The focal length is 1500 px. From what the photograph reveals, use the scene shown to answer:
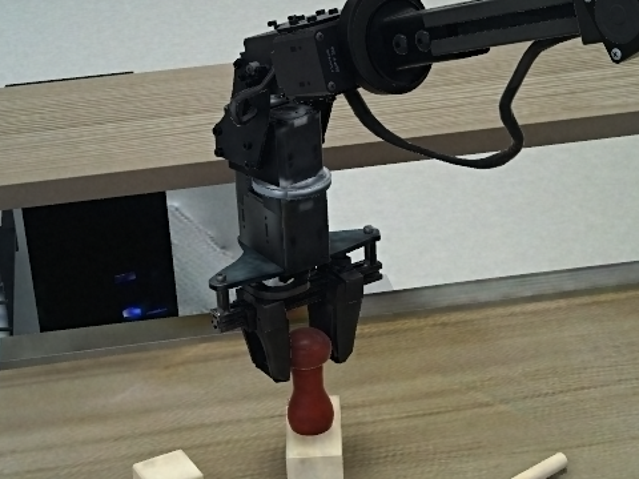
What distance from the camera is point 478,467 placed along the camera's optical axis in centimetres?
81.6

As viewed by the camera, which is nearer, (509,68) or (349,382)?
(349,382)

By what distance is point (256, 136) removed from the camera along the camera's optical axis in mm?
724

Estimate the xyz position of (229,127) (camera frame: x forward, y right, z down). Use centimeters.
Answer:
(74.0, -4.4, -5.6)

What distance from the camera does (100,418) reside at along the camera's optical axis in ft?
2.90

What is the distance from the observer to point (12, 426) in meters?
0.88

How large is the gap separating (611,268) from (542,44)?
0.46 m

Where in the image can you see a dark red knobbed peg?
[317,409]

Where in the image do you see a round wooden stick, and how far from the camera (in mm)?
(545, 473), 798 mm

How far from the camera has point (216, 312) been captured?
0.75 m

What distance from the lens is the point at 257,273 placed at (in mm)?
750

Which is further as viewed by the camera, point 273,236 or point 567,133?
point 567,133

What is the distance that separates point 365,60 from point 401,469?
0.26 m

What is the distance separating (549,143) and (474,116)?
0.160ft

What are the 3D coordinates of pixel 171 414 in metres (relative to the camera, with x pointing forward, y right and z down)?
(0.883, -0.088, 0.103)

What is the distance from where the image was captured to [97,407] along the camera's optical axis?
0.89m

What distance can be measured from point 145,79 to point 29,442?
0.29 metres

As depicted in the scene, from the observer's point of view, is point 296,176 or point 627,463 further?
point 627,463

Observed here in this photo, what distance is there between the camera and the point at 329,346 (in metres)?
0.78
